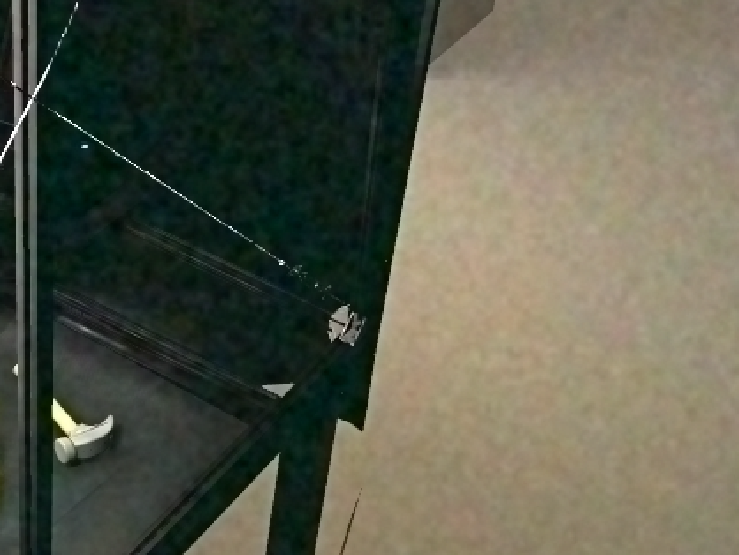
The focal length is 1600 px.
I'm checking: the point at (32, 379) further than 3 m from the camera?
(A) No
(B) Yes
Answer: (A)
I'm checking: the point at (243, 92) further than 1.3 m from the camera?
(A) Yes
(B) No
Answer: (A)
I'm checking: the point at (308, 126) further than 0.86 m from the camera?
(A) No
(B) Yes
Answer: (B)
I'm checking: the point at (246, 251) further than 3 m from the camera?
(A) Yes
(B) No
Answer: (B)
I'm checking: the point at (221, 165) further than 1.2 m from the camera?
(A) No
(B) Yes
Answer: (B)
